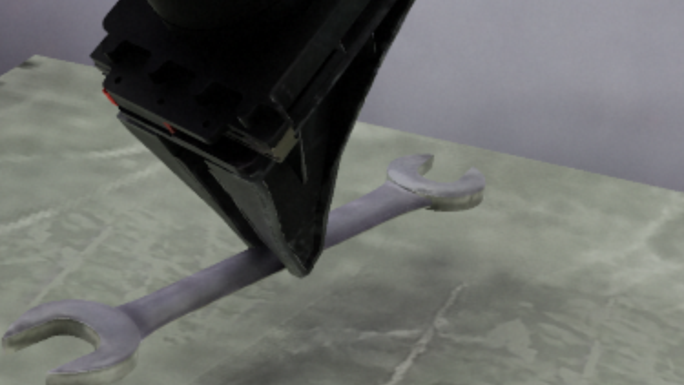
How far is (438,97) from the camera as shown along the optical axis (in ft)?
2.214

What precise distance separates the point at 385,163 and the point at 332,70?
24.0cm

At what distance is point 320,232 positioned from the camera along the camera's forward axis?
0.482 m

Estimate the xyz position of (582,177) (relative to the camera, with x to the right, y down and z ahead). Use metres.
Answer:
(0.111, -0.007, 0.653)

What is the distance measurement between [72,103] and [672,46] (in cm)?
29.5

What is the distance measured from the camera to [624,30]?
622 mm

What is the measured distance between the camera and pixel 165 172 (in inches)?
25.38

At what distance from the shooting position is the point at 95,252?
580mm

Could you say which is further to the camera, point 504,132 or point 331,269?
point 504,132

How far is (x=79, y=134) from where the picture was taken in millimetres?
677

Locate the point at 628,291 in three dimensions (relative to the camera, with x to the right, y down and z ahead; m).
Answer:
(0.115, 0.040, 0.568)

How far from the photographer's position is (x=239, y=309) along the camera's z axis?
0.547m

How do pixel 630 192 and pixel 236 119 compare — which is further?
pixel 630 192

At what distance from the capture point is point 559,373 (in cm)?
51.6

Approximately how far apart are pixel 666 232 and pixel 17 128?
309 millimetres

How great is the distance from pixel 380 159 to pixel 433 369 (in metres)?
0.169

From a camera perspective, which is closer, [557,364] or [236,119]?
[236,119]
